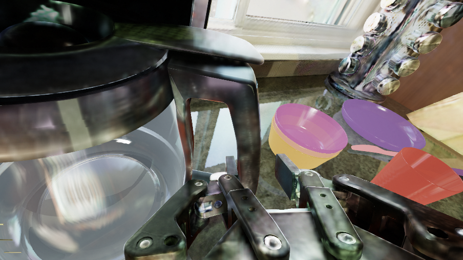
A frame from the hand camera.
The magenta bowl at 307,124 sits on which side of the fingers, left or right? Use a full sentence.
For alignment with the magenta bowl at 307,124, the direction of travel is right.
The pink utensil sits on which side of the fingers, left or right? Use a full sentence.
For alignment with the pink utensil, the direction of travel is right.
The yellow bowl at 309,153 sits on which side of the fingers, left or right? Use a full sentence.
For alignment with the yellow bowl at 309,153, the direction of travel is right.
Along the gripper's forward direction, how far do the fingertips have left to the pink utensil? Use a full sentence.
The pink utensil lies ahead of the gripper tips, along the gripper axis, by 9.4 in.
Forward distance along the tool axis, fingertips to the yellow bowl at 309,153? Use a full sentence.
Along the tool axis, the yellow bowl at 309,153 sits beyond the tool tip by 4.7 in.
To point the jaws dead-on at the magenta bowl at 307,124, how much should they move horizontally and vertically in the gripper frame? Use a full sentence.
Move the gripper 5.7 in to the right and 0.5 in down.
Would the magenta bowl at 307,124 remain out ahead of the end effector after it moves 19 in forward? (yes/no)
no
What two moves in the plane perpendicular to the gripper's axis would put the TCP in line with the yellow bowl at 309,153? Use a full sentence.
The gripper should go 4.2 in to the right and 1.3 in down.
